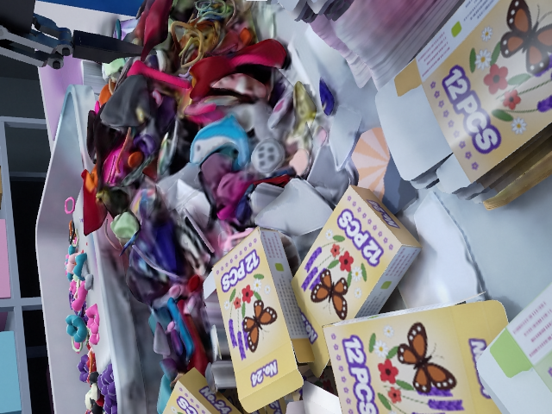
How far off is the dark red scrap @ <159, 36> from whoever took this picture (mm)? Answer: 435 mm
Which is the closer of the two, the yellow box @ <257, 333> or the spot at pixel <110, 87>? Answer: The yellow box @ <257, 333>
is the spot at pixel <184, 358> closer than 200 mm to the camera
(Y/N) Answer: N
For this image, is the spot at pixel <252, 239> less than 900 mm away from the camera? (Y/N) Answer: Y
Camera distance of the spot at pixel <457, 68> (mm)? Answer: 313 mm
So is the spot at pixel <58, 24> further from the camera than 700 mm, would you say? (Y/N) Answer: Y
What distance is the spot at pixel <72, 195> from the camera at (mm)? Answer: 1063 mm
